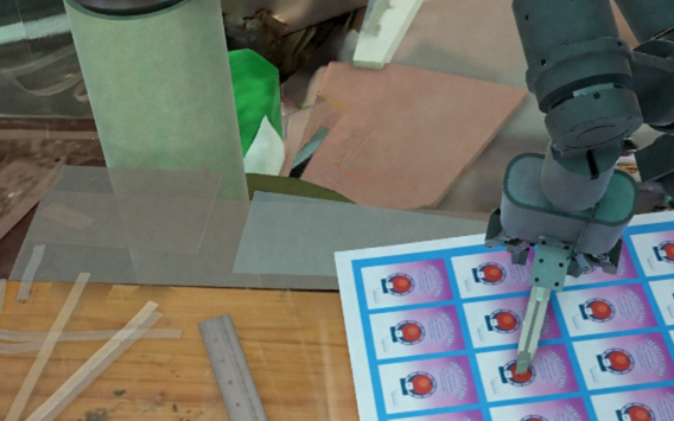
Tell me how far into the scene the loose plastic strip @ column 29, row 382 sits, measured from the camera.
Roughly 99.1 centimetres.
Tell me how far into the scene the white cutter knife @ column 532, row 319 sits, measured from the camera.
Roughly 100.1 centimetres.
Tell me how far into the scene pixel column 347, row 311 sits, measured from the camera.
Roughly 103.2 centimetres.
